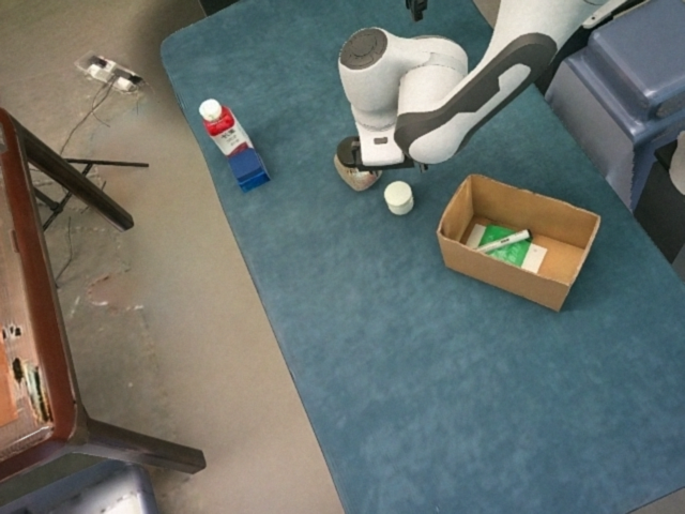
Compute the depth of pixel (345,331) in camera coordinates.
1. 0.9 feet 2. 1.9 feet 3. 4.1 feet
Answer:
3
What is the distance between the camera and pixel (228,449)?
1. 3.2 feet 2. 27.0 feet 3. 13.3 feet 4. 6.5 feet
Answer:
4
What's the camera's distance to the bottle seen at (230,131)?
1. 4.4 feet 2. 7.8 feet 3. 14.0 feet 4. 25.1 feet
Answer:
1
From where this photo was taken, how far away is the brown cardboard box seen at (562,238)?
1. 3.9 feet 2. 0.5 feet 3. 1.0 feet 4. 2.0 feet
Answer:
1
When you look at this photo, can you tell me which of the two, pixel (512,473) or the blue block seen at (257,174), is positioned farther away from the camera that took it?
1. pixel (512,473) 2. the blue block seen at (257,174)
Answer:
2
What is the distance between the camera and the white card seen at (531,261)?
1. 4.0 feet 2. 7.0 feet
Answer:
1
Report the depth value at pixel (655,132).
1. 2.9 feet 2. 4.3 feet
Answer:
2
